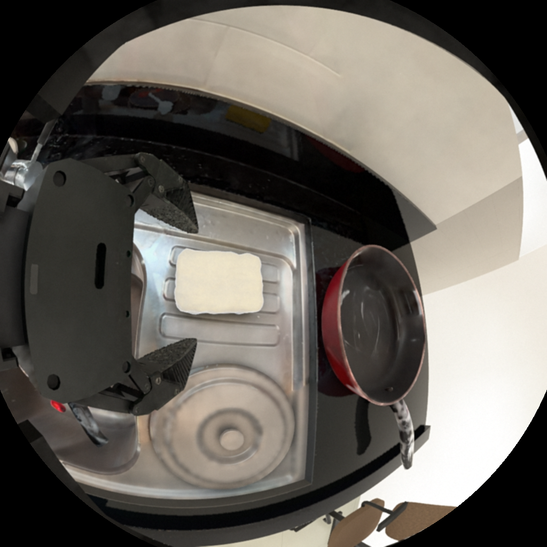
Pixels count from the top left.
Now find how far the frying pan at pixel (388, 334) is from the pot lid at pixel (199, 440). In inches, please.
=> 14 in
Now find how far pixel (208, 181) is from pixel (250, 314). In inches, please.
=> 8 in
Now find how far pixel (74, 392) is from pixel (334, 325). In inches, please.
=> 9 in
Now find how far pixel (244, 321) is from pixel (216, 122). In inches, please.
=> 11 in
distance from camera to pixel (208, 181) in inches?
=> 10 in
